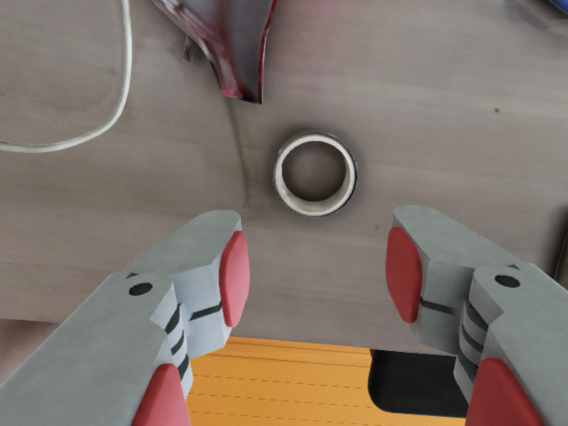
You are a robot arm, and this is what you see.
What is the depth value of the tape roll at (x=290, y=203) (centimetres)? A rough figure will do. Approx. 18 cm.
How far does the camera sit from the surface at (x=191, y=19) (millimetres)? Approx. 159 mm.
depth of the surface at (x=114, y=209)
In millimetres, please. Approx. 207 mm.
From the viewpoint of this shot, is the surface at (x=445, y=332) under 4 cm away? No.
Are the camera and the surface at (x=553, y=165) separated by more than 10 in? No.
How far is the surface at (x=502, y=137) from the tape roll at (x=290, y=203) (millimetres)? Approx. 130 mm.
